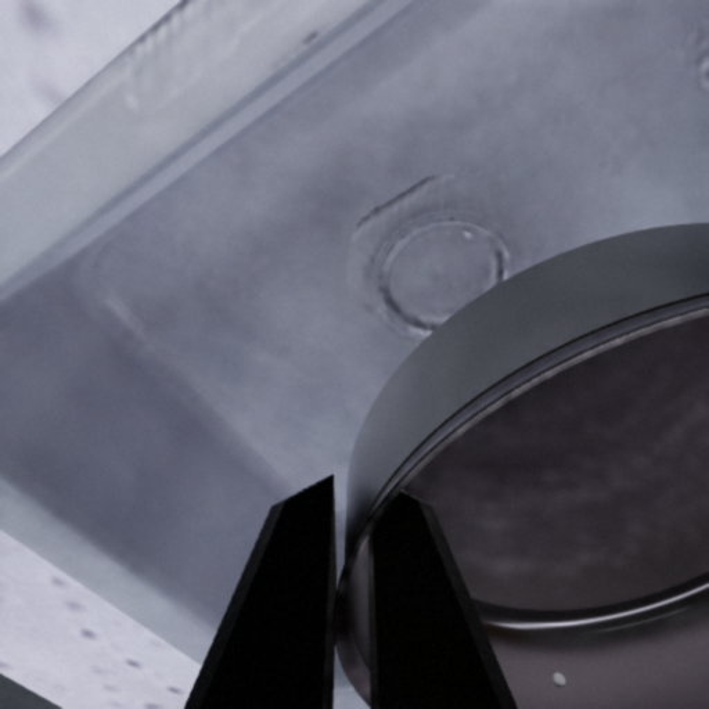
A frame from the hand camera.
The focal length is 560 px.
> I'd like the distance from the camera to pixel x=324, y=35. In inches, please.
~3.3 in
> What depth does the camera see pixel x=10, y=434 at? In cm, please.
~13.7 cm
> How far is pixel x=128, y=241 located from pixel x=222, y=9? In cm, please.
~10.5 cm
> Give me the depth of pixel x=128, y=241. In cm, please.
~17.1 cm
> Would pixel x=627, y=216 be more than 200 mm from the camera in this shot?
No
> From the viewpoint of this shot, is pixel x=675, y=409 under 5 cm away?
No
